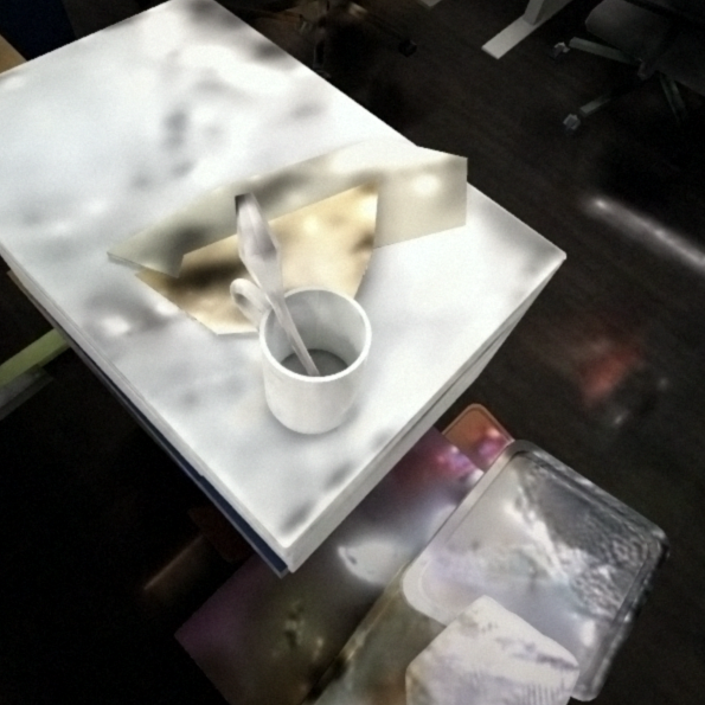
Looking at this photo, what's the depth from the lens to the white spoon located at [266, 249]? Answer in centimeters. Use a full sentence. Relative to the camera, the white spoon located at [266, 249] sits at a depth of 28.9 centimeters.
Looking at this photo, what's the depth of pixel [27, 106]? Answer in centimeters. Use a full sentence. Relative to the camera, pixel [27, 106] sits at a depth of 47.7 centimeters.
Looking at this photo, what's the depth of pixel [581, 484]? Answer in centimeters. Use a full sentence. Relative to the camera, pixel [581, 484] sits at a depth of 82.8 centimeters.
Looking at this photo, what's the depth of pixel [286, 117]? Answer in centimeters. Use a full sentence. Relative to the camera, pixel [286, 117] sits at a depth of 50.6 centimeters.
